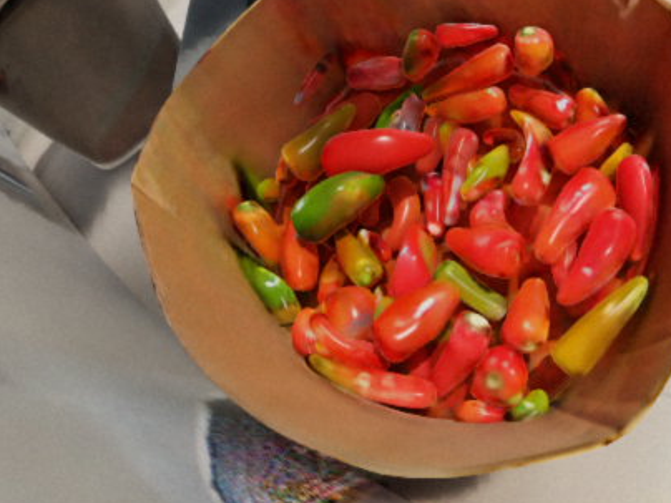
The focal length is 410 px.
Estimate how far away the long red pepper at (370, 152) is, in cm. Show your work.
Physical span ≈ 9.4 cm
Edges: (320, 154), (433, 150)
Span in the image = √((433 - 320)² + (154 - 150)²) = 113 px
Distance = focal length · physical span / span in the image = 410 · 9.4 / 113 = 34.1 cm
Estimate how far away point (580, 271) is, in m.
0.233
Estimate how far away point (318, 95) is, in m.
0.448
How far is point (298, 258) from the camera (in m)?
0.350
